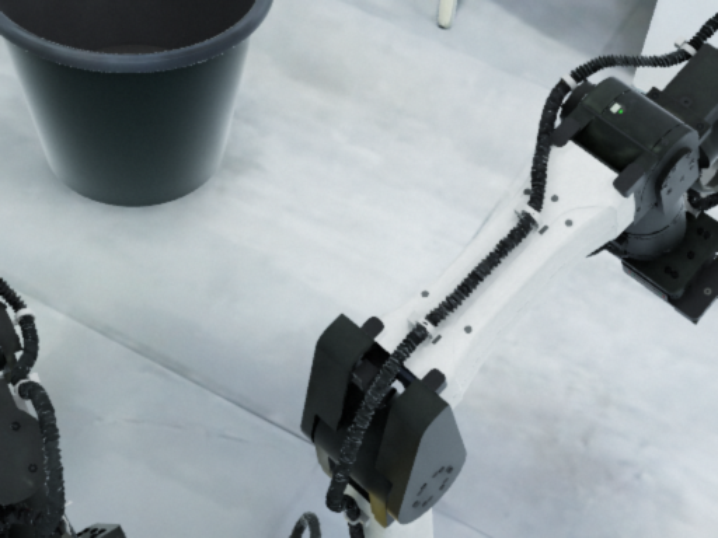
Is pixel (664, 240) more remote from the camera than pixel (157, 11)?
no
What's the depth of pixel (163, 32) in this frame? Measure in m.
1.62
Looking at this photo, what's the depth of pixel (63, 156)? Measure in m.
1.49
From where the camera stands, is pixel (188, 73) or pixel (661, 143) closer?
pixel (661, 143)
